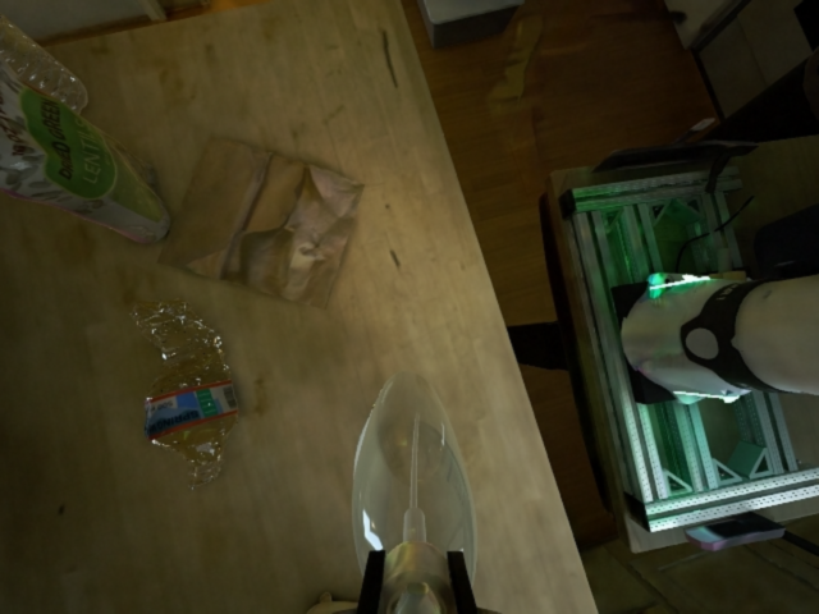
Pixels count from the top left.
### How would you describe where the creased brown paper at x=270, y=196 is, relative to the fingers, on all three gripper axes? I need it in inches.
6.6 left, then 10.3 up, then 9.2 forward

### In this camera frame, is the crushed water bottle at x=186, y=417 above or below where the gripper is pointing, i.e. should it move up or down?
up

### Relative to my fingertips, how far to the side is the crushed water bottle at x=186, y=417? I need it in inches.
8.6 left

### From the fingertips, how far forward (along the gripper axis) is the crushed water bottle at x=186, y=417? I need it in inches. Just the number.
7.0

